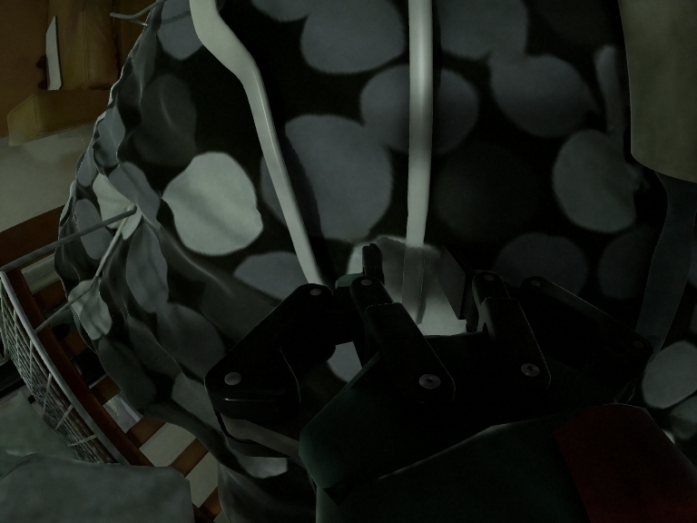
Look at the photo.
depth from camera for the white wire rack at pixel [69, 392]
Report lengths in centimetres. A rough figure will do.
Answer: 17 cm.
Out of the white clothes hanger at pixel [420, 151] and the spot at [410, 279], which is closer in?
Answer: The white clothes hanger at pixel [420, 151].
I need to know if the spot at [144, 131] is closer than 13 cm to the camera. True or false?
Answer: False.
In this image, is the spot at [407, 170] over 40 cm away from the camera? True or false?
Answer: False.
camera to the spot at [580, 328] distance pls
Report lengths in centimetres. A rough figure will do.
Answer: 10 cm.
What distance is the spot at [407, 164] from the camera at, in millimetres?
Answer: 163 mm.
